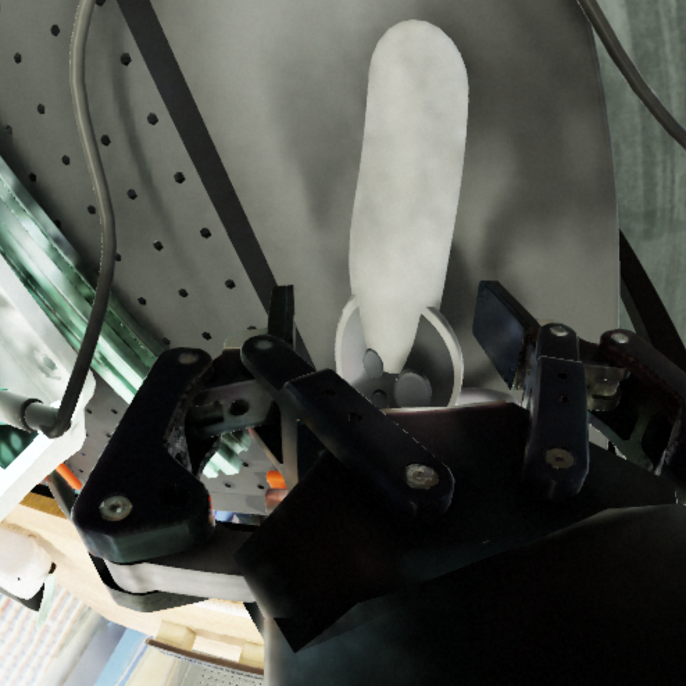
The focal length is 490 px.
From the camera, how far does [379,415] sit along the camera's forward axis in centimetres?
9.0

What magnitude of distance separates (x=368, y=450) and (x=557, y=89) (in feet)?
0.446

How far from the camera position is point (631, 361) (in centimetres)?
11.6

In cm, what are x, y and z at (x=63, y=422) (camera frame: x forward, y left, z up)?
(13.7, 8.8, -2.8)

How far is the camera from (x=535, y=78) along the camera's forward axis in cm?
13.9

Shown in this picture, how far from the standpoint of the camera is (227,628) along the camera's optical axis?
0.667 metres

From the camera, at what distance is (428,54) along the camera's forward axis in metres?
0.109

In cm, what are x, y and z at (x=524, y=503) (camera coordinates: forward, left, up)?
(7.8, -3.2, -2.8)

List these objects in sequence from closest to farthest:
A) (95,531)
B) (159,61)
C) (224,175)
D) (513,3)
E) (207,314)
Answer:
(95,531)
(513,3)
(159,61)
(224,175)
(207,314)

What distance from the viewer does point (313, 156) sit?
172 millimetres

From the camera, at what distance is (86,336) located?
14.9 cm

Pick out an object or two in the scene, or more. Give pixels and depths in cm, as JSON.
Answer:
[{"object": "controller", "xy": [414, 100], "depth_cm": 11.5}]

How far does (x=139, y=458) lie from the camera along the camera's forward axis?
0.268ft

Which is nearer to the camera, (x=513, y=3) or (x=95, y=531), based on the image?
(x=95, y=531)

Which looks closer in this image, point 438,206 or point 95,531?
point 95,531

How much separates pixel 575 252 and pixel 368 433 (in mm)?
137

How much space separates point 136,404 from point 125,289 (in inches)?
5.50

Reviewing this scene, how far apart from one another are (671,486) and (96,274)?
235 mm
